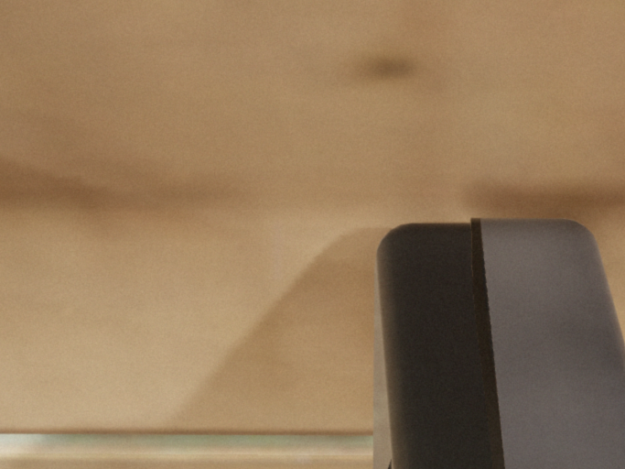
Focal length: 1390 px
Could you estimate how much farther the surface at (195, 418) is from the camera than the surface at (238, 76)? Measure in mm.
57 mm
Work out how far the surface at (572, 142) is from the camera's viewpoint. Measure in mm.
75 mm
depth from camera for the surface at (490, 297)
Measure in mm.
66 mm
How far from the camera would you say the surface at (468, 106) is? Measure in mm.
71 mm
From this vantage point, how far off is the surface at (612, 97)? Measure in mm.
70 mm
